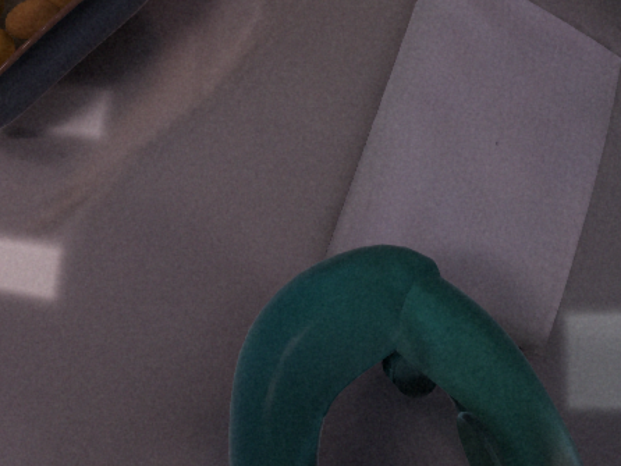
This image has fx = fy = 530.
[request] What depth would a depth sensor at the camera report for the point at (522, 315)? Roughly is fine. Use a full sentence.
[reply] The distance from the camera to the point at (522, 315) is 18 cm.
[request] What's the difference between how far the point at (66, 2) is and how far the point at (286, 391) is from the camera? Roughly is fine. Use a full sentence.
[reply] Behind the point at (286, 391), at a greater camera distance, sits the point at (66, 2), by 7 cm.
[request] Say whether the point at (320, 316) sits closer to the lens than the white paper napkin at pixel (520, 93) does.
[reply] yes
